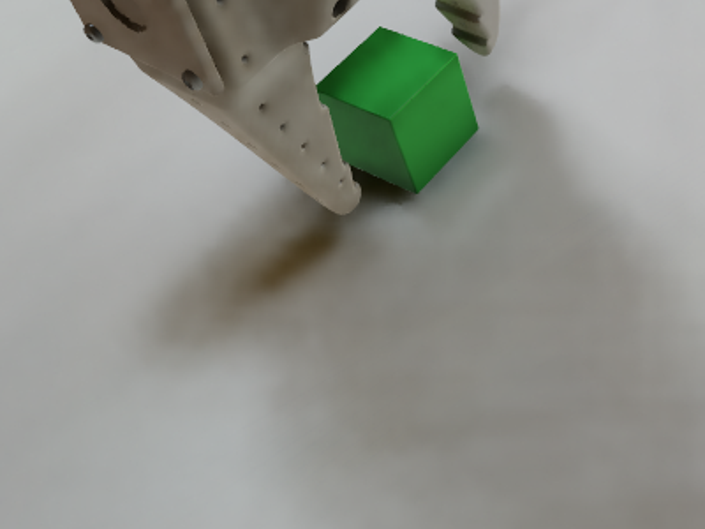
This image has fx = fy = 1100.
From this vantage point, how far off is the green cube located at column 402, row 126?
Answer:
0.250m
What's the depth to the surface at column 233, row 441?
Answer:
0.234m
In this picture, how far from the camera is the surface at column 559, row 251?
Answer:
0.240m
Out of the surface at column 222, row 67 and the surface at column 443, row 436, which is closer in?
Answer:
the surface at column 222, row 67
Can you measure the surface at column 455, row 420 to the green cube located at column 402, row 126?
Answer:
0.069m
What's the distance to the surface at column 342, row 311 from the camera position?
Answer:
0.248m
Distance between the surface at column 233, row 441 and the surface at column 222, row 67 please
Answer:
0.084m
